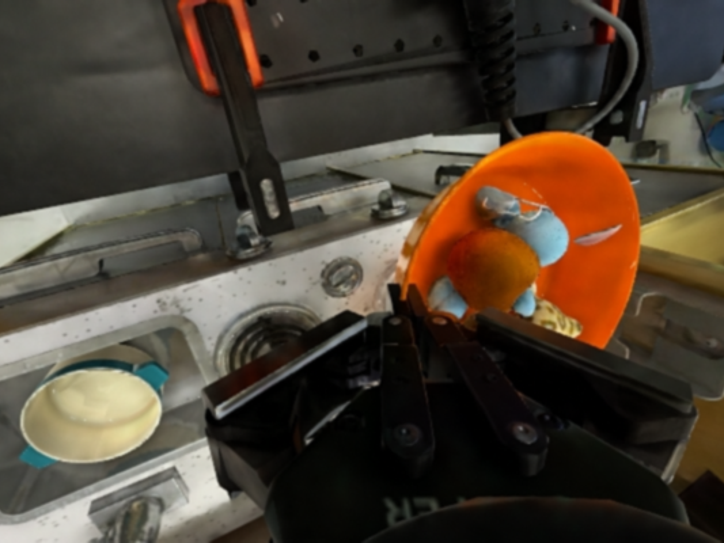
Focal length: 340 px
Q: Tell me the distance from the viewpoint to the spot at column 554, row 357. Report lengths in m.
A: 0.106 m.
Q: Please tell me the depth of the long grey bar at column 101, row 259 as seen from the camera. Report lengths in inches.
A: 16.7 in.
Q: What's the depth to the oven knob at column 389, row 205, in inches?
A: 17.8 in.
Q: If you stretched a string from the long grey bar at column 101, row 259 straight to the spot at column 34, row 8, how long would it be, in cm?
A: 36.0 cm.
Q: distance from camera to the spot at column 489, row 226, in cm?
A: 20.8 cm.
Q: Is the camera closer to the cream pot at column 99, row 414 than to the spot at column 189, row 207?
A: Yes.
